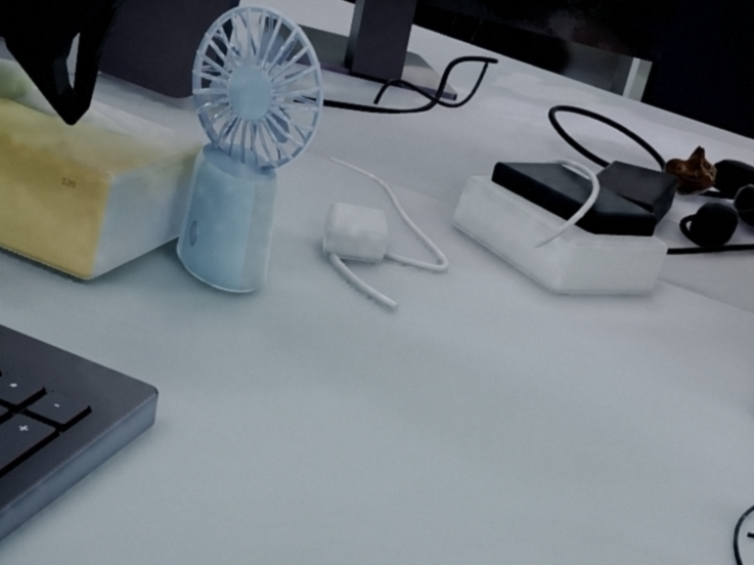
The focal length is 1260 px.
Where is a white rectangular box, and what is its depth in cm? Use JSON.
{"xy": [584, 250], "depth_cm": 73.6}
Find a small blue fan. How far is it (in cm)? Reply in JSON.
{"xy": [215, 214], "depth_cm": 59.6}
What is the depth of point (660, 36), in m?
1.171
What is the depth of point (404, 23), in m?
1.105
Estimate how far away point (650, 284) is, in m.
0.781
